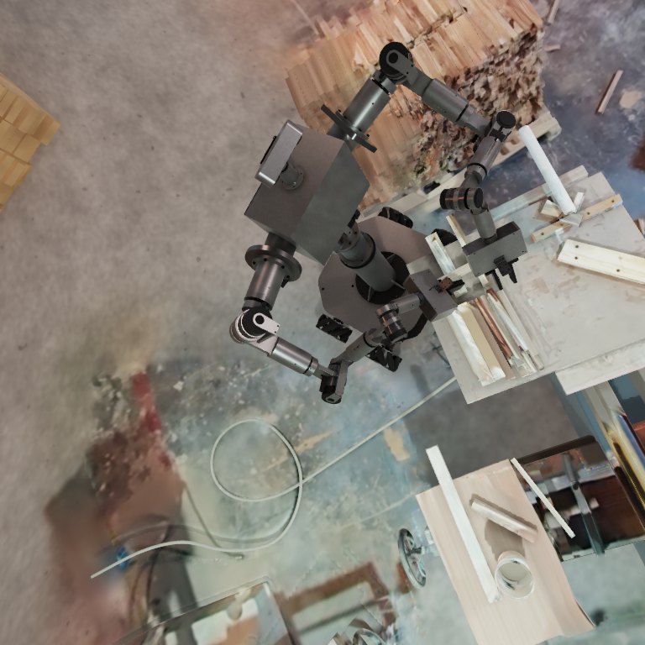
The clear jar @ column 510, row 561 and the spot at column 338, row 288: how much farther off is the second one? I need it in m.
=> 0.77 m
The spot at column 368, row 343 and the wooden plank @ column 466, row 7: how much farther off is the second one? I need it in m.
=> 0.47 m
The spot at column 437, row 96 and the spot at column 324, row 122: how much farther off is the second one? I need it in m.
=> 0.82 m
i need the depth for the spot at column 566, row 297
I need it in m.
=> 1.29 m
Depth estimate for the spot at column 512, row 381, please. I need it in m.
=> 1.30 m
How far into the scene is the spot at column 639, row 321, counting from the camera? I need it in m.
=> 1.22 m
